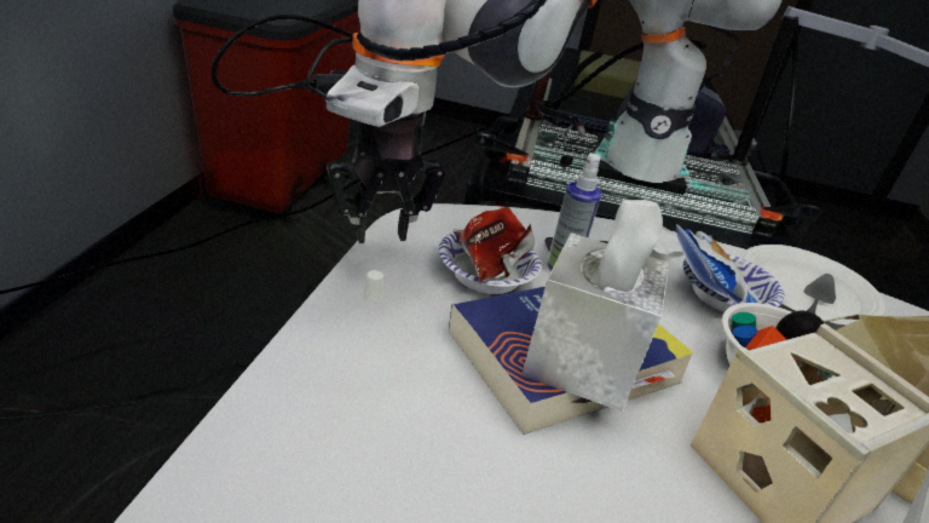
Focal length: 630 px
What's the z-distance of the wooden shape sorter cube at x=805, y=469 from the camera? Roughly is fine.

About 23 in.

Out of the red snack bag at x=491, y=242 and the white tissue at x=630, y=231, which one is the farther away?

The red snack bag.

Can you tell how far the silver tissue box at x=601, y=337 is from the camera? Roughly is fine.

About 25 in.

Roughly how far is the wooden shape sorter cube at x=805, y=469 from the silver tissue box at x=601, y=337 in the actual scene? Roughly is fine.

About 8 in.

Compute the norm of the vector from the blue snack bag at x=697, y=257 to the white tissue at x=630, y=231. Roughly is fine.

About 13 in.

